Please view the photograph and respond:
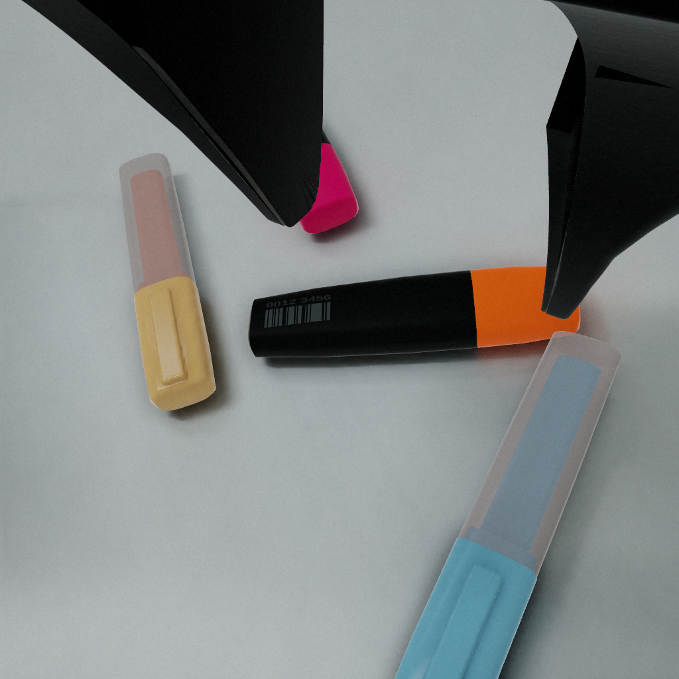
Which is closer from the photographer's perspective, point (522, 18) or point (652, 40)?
point (652, 40)

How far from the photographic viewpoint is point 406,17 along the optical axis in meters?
0.33

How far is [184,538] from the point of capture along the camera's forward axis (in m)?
0.21

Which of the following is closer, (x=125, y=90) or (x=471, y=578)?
(x=471, y=578)

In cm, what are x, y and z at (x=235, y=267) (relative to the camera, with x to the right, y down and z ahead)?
(-3.9, -2.7, 26.4)

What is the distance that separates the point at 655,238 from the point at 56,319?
21.7 centimetres

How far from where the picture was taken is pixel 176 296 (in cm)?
24.2

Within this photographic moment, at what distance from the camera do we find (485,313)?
0.21 meters

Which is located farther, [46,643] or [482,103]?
[482,103]

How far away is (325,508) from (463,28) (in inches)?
8.86

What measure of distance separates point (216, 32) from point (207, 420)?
0.474 ft

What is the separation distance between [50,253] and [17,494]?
0.339 ft

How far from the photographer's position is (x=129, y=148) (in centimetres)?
31.3

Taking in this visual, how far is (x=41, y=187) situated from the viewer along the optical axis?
0.31 metres

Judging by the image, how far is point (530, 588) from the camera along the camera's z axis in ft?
0.57

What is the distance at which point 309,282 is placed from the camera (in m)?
0.25

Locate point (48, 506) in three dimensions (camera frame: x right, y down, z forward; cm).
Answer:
(-9.3, 5.3, 22.5)
